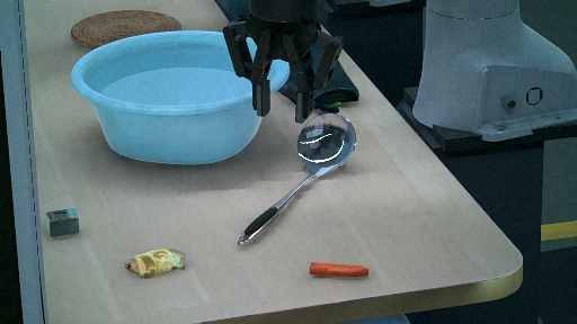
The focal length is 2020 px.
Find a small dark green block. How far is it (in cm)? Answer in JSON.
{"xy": [56, 218], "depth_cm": 218.7}
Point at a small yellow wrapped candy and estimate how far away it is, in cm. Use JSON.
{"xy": [140, 264], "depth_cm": 210.6}
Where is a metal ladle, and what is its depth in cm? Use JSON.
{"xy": [325, 145], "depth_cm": 235.3}
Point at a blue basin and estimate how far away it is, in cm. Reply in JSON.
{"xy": [187, 83], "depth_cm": 245.7}
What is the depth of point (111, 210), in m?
2.250
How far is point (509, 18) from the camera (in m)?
2.381
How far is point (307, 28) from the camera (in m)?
2.161
